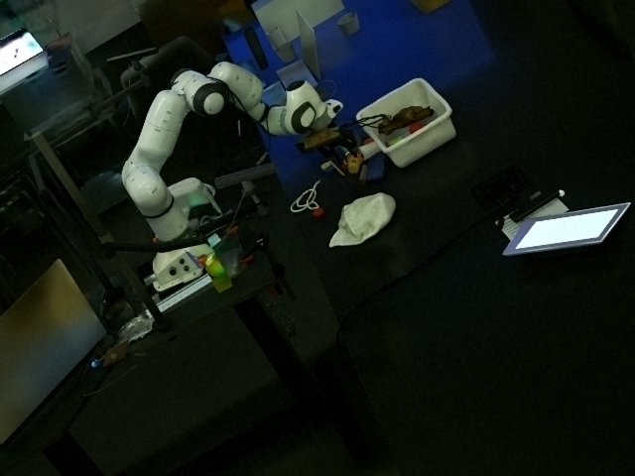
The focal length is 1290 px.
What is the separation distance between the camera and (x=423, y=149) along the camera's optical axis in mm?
4262

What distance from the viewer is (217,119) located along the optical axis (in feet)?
18.98

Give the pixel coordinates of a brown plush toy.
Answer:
[420, 114]

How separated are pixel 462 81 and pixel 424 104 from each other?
0.17m

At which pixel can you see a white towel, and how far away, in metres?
(353, 226), 4.068 metres

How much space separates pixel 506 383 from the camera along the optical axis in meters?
3.23

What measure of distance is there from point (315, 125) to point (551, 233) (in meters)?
1.02

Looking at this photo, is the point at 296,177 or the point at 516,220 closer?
the point at 516,220

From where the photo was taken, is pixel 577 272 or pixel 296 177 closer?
pixel 577 272

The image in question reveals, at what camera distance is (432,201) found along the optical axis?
4049 mm

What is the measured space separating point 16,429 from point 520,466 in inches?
65.37

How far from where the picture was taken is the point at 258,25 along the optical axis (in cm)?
592.8

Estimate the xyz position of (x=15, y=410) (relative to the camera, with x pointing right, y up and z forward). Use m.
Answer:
(-0.910, -0.518, 3.873)

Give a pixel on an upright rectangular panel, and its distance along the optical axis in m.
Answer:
(310, 56), 5.208 m

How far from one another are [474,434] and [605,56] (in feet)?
5.43

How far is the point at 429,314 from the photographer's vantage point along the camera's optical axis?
3.60 metres

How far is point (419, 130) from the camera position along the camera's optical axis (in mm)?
4217

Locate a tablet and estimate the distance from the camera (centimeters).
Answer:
(576, 229), 351.7 centimeters

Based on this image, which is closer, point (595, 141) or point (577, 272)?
point (577, 272)

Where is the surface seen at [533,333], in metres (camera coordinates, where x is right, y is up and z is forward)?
(0.558, -0.248, 3.326)

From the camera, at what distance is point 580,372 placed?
3131mm
